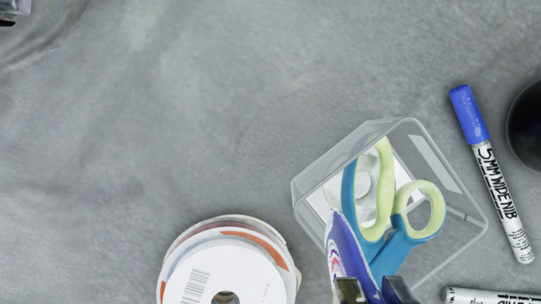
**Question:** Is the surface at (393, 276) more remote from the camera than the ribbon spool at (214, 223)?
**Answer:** no

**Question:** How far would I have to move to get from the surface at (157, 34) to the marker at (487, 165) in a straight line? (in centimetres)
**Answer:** They're about 27.4 centimetres apart.

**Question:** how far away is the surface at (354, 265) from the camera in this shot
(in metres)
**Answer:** 0.181 metres.

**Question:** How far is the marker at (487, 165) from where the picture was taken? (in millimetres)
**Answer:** 385 millimetres from the camera.

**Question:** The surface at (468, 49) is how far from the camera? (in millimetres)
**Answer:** About 382 millimetres from the camera.

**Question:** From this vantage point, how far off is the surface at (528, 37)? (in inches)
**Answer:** I'd estimate 15.2 inches.

